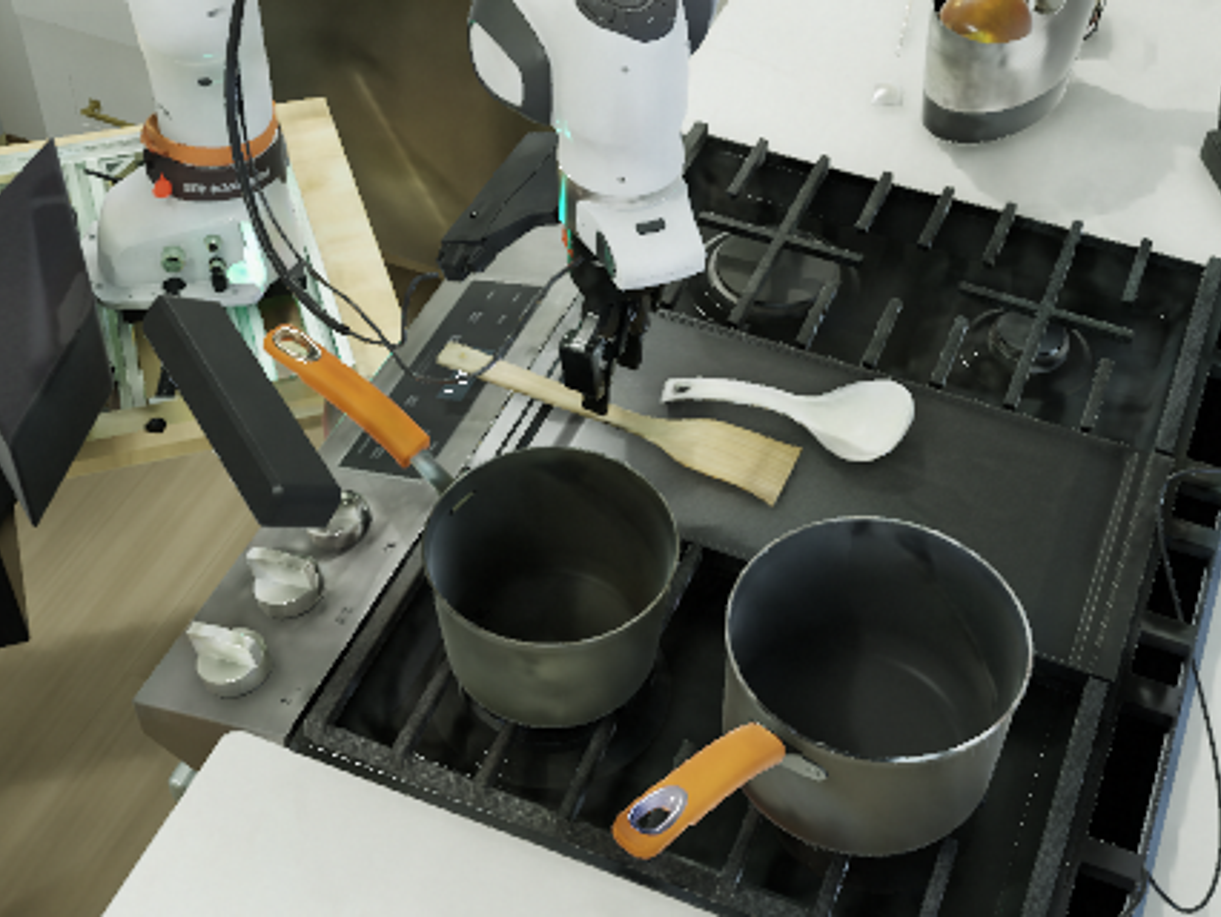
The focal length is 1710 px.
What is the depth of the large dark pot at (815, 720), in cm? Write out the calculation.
True size ≈ 18.2 cm
Edge pixels: (725, 663), (983, 793)
Size in pixels = √((983 - 725)² + (793 - 663)²) = 289 px
Distance = focal length · true size / size in pixels = 1710 · 18.2 / 289 = 107.7 cm
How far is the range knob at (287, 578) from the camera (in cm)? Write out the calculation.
True size ≈ 4.8 cm
Edge pixels: (282, 553), (296, 616)
Size in pixels = √((296 - 282)² + (616 - 553)²) = 65 px
Distance = focal length · true size / size in pixels = 1710 · 4.8 / 65 = 126.3 cm
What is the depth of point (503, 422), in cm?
135.2
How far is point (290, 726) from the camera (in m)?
1.176
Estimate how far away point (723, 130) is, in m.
1.663
